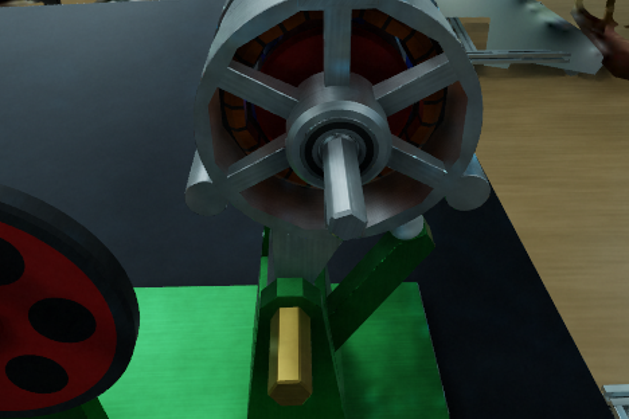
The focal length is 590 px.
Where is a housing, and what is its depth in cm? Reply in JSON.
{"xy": [292, 231], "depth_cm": 22.0}
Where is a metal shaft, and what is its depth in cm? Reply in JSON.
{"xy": [338, 176], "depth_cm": 16.7}
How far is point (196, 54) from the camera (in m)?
0.676
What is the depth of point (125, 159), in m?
0.498
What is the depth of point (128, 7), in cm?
81.9
